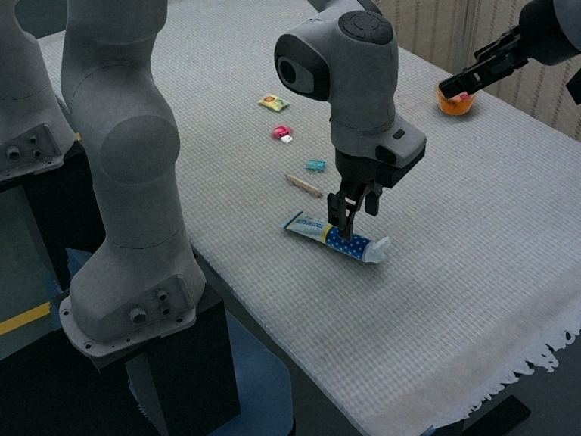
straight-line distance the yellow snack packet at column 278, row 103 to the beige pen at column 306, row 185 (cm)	29
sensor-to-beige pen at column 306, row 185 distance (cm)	125
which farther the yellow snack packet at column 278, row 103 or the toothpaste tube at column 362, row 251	yellow snack packet
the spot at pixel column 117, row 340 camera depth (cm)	100
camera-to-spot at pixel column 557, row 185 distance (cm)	124
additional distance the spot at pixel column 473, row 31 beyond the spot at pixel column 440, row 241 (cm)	97
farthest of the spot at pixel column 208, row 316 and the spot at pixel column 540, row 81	spot at pixel column 540, row 81
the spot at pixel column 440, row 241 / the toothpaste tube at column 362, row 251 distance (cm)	15
